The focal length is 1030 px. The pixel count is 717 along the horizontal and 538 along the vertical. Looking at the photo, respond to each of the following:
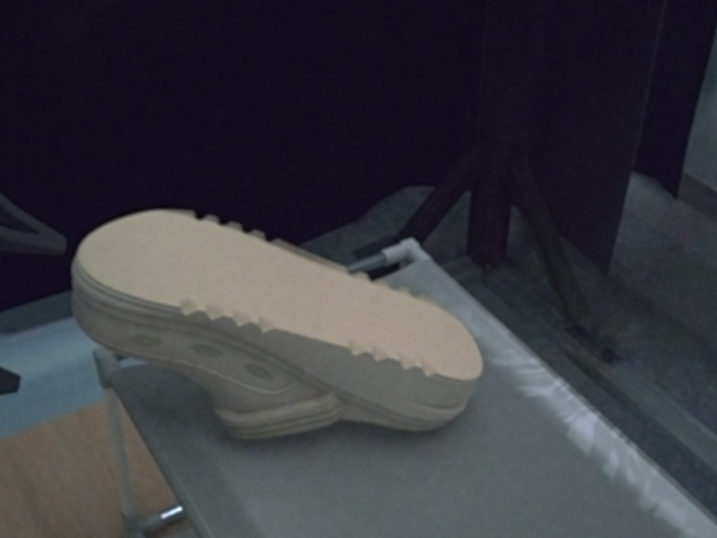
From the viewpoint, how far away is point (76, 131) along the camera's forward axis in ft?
5.931

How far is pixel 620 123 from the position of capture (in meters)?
1.744

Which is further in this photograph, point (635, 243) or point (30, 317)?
point (635, 243)

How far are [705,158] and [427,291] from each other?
67.47 inches

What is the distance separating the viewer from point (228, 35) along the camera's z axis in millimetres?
1861

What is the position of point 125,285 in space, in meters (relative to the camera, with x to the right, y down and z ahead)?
(-0.133, 0.009, 0.595)

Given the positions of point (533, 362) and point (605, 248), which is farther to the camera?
point (605, 248)

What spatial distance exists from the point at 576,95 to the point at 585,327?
0.465 metres

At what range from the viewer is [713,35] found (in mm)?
2125

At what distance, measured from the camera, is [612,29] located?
5.652 feet

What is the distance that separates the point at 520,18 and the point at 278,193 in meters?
0.623

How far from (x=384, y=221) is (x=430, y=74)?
348 millimetres

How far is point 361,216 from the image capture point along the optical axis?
2.332 metres

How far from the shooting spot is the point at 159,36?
5.830 feet

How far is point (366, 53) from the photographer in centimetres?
207.8

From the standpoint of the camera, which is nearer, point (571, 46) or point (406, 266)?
point (406, 266)

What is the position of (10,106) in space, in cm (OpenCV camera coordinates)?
(-58.9, -27.7, 176.4)
